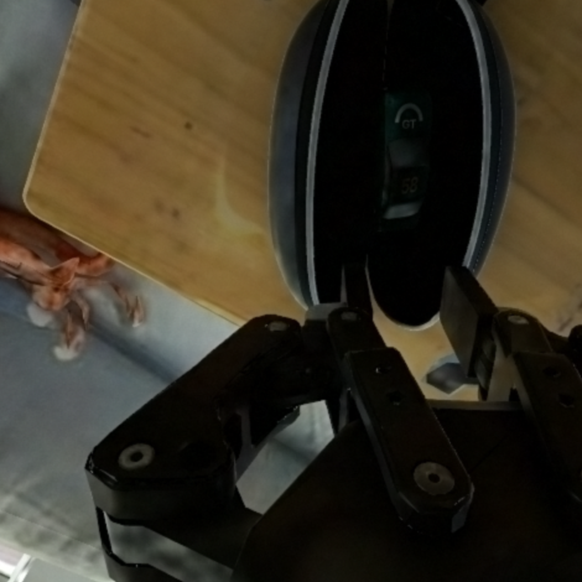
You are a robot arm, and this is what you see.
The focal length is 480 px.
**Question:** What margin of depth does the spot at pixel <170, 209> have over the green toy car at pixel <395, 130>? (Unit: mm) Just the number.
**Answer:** 68

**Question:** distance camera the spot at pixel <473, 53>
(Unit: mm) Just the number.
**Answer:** 203

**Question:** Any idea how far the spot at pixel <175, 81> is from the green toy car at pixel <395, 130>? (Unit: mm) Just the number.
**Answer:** 112

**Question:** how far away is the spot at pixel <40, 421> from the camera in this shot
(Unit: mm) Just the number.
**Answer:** 894

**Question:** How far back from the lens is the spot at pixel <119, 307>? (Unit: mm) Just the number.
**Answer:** 1003

